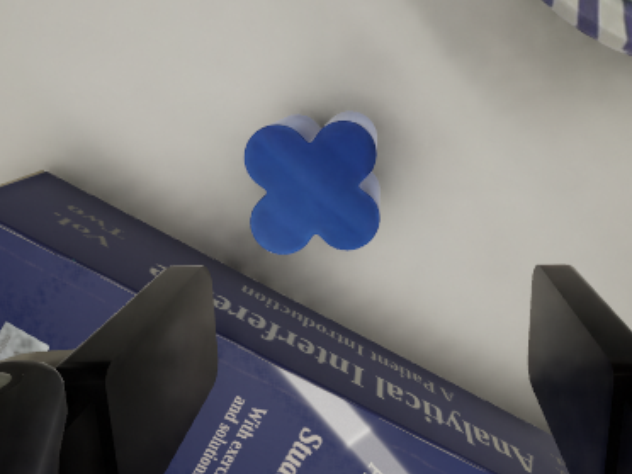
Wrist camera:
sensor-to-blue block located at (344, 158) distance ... 6.1 inches
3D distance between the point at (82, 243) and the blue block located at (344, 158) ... 3.2 inches
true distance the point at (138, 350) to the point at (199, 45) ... 5.5 inches
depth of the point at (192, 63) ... 7.6 inches
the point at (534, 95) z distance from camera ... 7.2 inches
